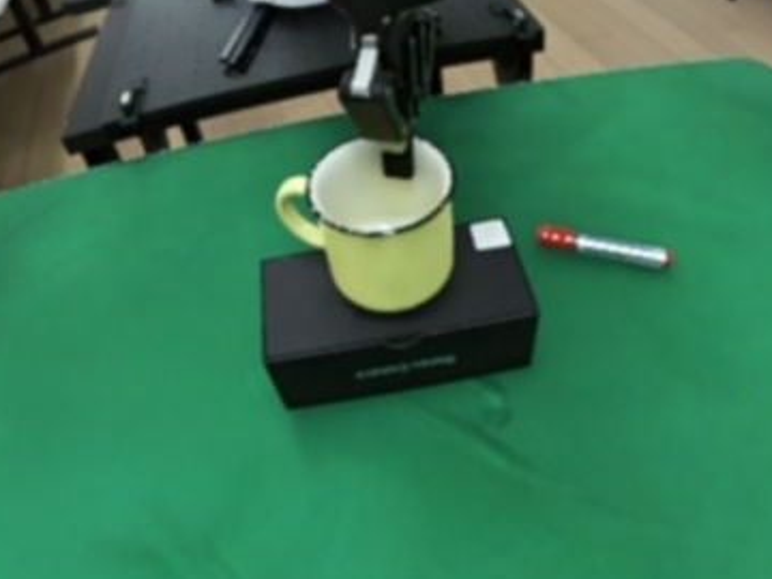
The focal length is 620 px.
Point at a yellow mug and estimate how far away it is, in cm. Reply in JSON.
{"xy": [387, 249], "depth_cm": 37.2}
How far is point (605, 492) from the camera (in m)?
0.40
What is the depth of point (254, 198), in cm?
66.6
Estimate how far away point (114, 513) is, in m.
0.44
